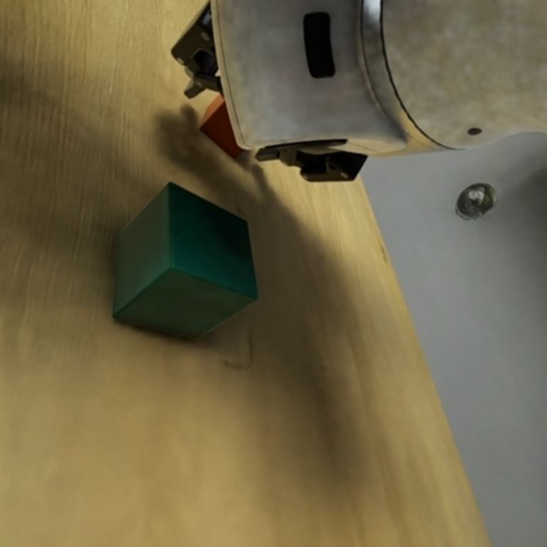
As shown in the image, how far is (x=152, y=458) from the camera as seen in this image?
0.597 ft

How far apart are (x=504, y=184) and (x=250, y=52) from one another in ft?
2.703

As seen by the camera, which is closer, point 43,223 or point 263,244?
point 43,223

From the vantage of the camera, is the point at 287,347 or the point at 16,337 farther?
the point at 287,347

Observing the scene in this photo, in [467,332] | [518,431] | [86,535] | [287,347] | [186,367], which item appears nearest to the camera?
[86,535]

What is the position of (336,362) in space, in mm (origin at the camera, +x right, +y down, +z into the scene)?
(48, 68, 325)

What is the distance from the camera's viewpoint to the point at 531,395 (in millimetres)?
692

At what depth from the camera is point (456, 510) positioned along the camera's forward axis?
1.138 ft

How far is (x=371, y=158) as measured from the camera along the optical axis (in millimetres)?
1089

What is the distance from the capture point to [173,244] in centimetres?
18.0

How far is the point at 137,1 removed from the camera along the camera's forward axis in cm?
37.7

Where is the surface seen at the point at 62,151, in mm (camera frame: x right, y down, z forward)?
(-114, -66, 229)

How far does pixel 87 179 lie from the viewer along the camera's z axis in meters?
0.233

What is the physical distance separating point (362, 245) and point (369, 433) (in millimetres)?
232

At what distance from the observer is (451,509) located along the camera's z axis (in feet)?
1.124

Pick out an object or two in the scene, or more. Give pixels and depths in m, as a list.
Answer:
- green block (209,259): 0.193 m

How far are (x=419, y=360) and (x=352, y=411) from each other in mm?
165

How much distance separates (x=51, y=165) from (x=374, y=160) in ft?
3.166
